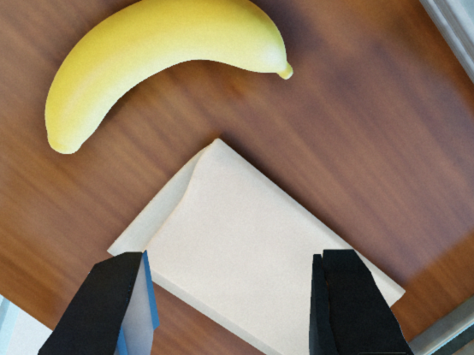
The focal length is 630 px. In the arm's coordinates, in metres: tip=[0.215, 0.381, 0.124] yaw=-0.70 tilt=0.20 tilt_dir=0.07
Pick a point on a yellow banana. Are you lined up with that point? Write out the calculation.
Yellow banana: at (129, 43)
Going straight down, the gripper lands at: (205, 154)
Offset right in the image ≈ -0.023 m
Offset up in the image ≈ 0.046 m
Image right, in the arm's axes = (cos(yaw), sin(yaw)) = (cos(-0.70), sin(-0.70)) = (0.765, -0.644)
Image up, in the arm's axes = (-sin(yaw), cos(yaw)) = (0.644, 0.765)
Move = offset right * image right + offset up * image up = -0.023 * (0.765, -0.644) + 0.046 * (0.644, 0.765) = (0.012, 0.050) m
Target = tip + move = (0.215, 0.381) + (0.012, 0.050) = (0.227, 0.431) m
Distance to move = sqrt(0.012^2 + 0.050^2) = 0.051 m
Lined up (within 0.02 m)? 0.051 >= 0.02, so no
